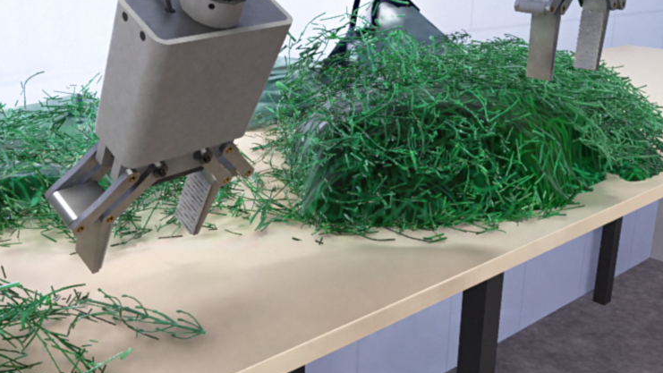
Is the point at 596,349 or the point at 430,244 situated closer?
the point at 430,244

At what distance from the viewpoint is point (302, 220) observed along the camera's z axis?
831 mm

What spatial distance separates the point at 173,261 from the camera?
72.4 cm

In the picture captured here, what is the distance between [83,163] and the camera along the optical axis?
486 millimetres

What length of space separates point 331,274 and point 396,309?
0.08m

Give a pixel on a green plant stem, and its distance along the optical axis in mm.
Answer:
(116, 306), 610 mm

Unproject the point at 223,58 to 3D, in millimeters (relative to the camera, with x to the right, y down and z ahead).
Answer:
(-60, -72, 445)

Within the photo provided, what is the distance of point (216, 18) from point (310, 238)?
0.39 metres

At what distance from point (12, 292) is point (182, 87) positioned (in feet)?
0.67

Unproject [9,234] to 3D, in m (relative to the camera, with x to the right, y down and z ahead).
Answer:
(-0.317, 0.048, 0.783)

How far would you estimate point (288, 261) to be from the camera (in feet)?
2.39

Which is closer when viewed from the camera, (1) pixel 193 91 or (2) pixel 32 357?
(1) pixel 193 91

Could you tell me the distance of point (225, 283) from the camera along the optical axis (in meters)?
0.68

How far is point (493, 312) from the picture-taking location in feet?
3.71

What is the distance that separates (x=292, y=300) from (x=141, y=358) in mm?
139

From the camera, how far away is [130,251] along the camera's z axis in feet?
2.45

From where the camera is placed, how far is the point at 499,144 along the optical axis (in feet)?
2.92

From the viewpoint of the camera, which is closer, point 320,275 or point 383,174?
point 320,275
